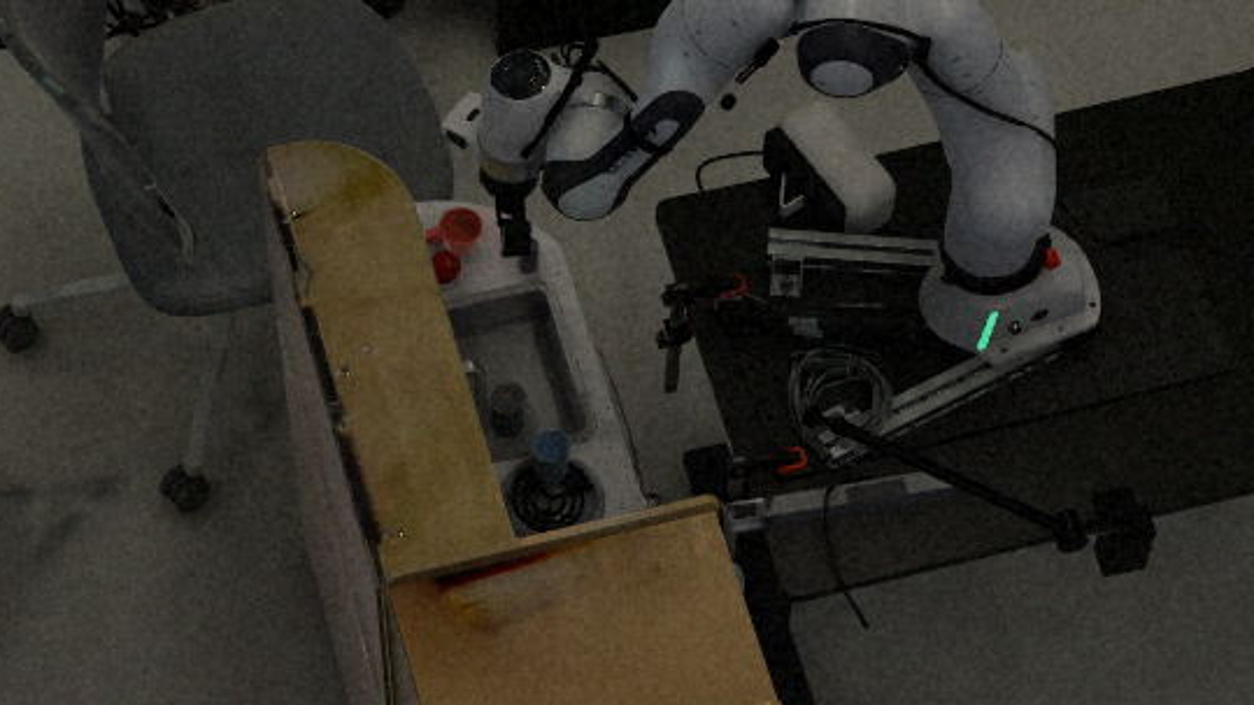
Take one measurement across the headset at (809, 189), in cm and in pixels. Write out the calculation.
True span: about 14.0 cm
Endpoints: (779, 215), (864, 144)
Span in pixels = sqrt((864 - 779)^2 + (215 - 144)^2) = 111 px
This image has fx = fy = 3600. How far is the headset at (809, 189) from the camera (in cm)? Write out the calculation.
Depth = focal length * true span / span in pixels = 3600 * 14.0 / 111 = 454.1 cm
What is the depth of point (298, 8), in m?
5.086
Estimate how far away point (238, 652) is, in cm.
511.6
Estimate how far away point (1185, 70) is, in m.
5.597
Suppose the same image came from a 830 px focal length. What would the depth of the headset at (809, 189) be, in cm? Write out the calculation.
Depth = focal length * true span / span in pixels = 830 * 14.0 / 111 = 104.7 cm
